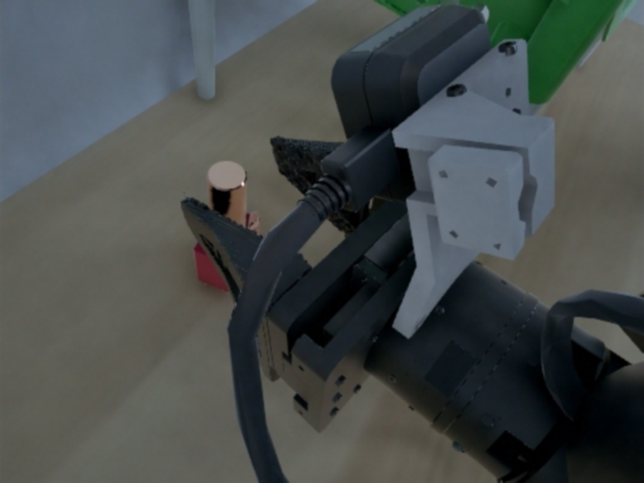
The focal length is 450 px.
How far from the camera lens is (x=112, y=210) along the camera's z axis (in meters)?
0.253

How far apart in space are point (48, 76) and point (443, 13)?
8.12 inches

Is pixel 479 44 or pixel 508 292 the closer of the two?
pixel 479 44

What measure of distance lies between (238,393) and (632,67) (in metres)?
0.513

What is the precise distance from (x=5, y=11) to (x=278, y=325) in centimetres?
18.6

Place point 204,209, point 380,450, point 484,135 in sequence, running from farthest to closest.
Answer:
point 380,450 > point 204,209 > point 484,135

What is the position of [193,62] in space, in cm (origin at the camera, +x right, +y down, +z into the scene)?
(-9.0, -12.5, 31.3)

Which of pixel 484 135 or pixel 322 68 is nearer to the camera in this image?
pixel 484 135

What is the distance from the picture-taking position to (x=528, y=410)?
0.125 m

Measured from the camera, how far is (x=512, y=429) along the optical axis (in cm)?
12.7

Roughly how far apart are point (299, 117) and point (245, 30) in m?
0.088

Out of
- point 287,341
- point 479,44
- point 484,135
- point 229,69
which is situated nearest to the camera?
point 484,135

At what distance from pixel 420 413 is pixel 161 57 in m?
0.259

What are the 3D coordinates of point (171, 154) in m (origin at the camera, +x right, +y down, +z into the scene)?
(-0.095, -0.055, 0.282)

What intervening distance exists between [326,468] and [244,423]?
13.0 cm

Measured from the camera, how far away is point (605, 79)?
41.6 cm

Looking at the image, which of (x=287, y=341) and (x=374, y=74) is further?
(x=287, y=341)

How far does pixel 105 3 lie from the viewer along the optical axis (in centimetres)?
23.0

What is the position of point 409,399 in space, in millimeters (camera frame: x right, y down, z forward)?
(29, 52, 148)

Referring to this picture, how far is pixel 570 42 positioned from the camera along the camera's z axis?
0.482 feet

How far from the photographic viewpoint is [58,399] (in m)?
0.197

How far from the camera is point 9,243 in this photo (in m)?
0.232

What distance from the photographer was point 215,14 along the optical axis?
30.5cm
